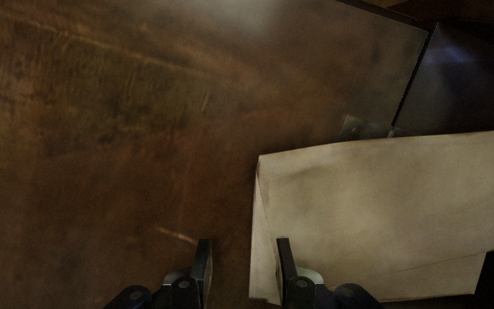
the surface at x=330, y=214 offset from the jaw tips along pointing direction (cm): 1.7
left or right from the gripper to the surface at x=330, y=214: right
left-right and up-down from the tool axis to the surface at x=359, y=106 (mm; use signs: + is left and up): -68, 81
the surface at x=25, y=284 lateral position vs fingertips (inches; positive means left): 5.9
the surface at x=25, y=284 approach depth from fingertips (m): 0.020
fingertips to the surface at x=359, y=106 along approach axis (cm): 2.5
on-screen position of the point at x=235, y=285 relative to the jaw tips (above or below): below
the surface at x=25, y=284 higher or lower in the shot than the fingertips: lower
